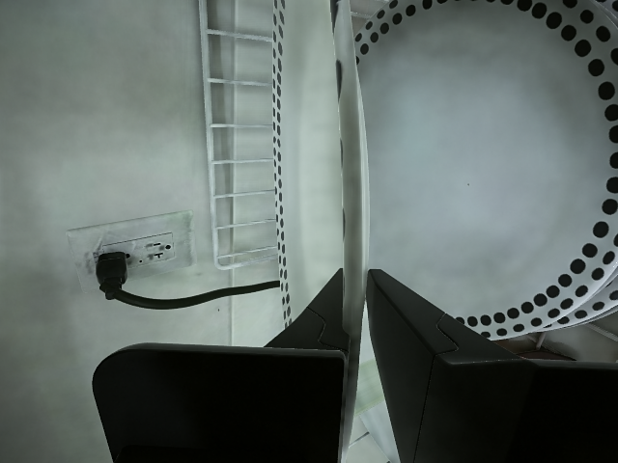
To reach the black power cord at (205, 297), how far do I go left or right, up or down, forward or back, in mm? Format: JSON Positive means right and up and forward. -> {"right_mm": -130, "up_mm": -133, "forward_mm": 194}
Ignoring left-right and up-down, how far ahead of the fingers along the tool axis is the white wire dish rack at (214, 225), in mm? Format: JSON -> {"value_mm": 231}
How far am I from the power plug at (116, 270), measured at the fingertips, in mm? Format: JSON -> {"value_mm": 284}
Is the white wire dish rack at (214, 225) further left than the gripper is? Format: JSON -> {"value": true}
